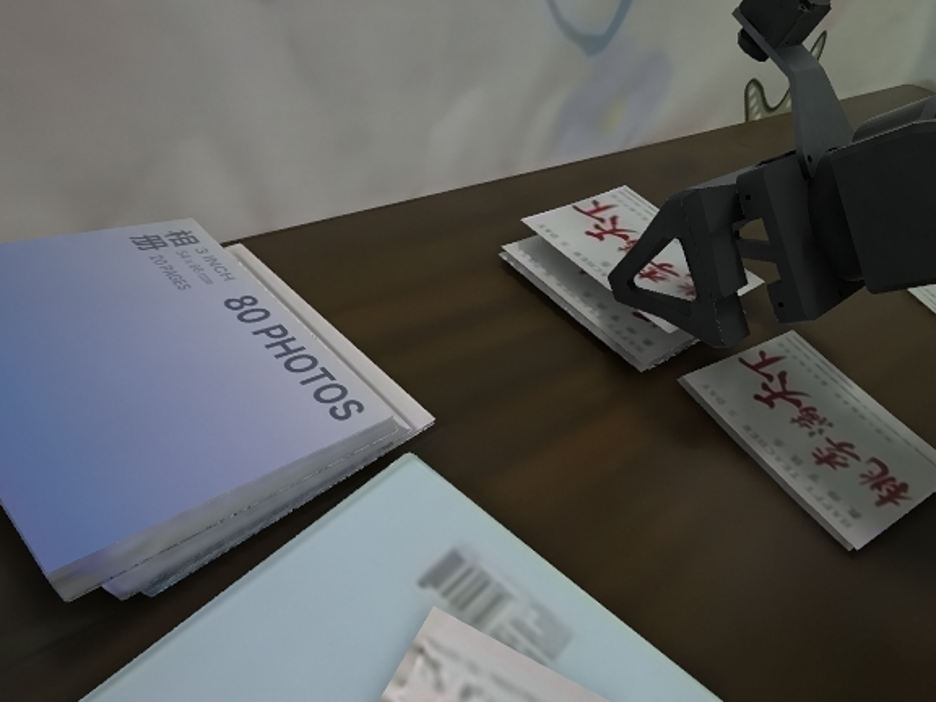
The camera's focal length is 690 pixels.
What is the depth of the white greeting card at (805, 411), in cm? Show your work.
Real span ≈ 10.9 cm
Edges: (742, 351), (909, 510)
Apparent span = √((909 − 742)² + (510 − 351)²) = 231 px
Depth = focal length × real span / apparent span = 690 × 10.9 / 231 = 32.6 cm
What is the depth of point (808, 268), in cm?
27.7
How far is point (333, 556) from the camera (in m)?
0.226
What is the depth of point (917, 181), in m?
0.238
